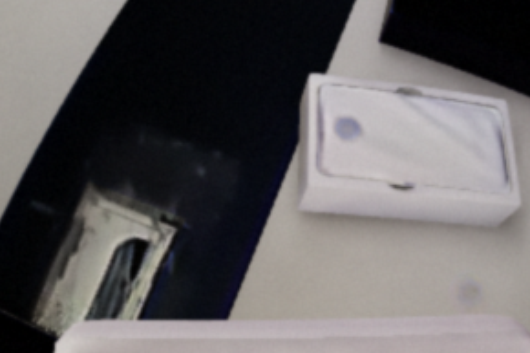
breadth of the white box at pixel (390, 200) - 0.11 meters
